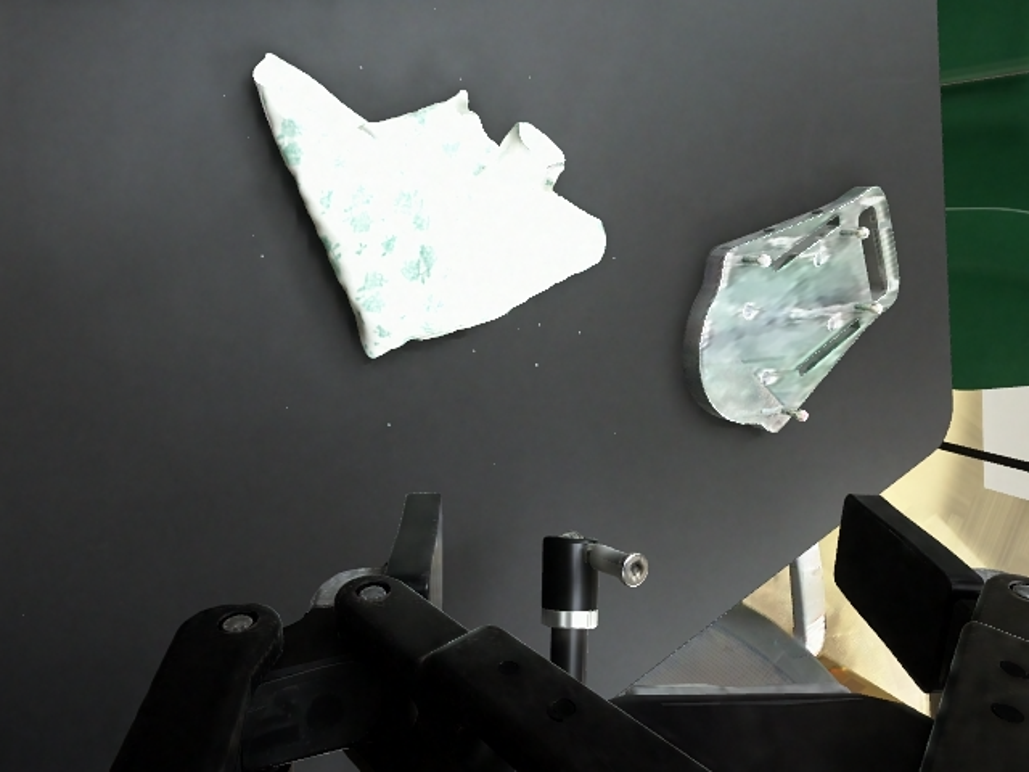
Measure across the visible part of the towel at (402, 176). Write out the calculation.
Physical size ≈ 15.0 cm
Edge pixels: (310, 216), (528, 123)
Size in the image = √((528 - 310)² + (216 - 123)²) = 237 px
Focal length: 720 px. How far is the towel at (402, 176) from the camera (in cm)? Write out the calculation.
Distance = focal length · physical size / size in the image = 720 · 15.0 / 237 = 45.6 cm
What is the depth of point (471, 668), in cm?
8.6
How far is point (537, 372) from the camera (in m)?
0.555
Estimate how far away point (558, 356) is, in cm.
56.3
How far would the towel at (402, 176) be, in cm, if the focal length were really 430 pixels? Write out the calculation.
Distance = focal length · physical size / size in the image = 430 · 15.0 / 237 = 27.2 cm
